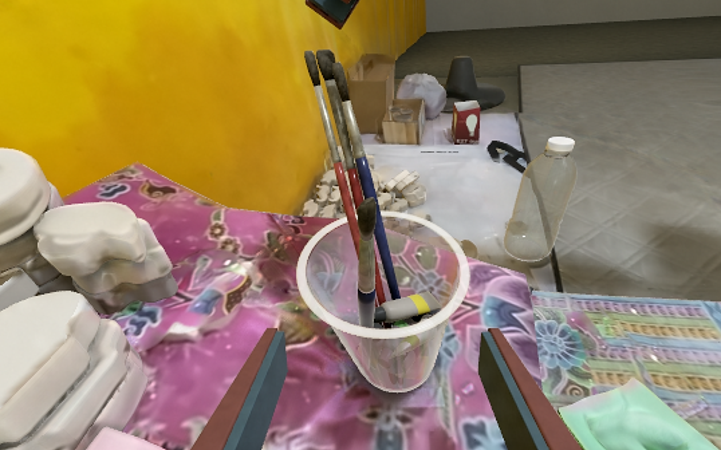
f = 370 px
Prompt: Tell me how far it is between the small open box at [398, 117] and the white spiral seashell at [8, 194]. A rough figure will do.
Response: Best guess: 112 cm.

Prompt: Depth of the white spiral seashell at [8, 194] from the viewer? A rough figure will do.
Response: 21 cm, roughly.

Prompt: Tell me the distance between the surface at [267, 350] and the clear plastic bottle at [556, 185]. A rough figure will do.
Response: 58 cm

